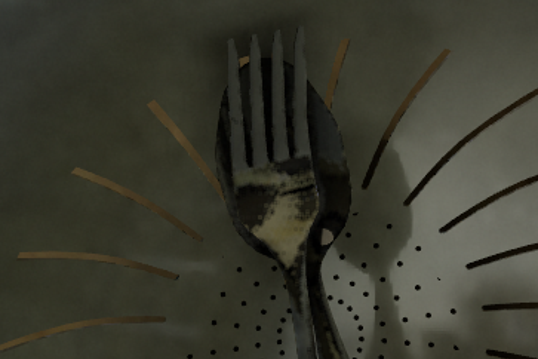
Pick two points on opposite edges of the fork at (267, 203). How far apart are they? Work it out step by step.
Real span: about 2.7 cm
Edge pixels: (235, 207), (318, 199)
Span in the image = sqrt((318 - 235)^2 + (207 - 199)^2) = 83 px
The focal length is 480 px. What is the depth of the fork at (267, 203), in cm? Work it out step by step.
Depth = focal length * real span / span in the image = 480 * 2.7 / 83 = 15.6 cm
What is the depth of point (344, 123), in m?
0.18
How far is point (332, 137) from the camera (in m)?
0.15
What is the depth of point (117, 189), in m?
0.22
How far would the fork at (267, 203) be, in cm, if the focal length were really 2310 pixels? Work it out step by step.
Depth = focal length * real span / span in the image = 2310 * 2.7 / 83 = 75.1 cm
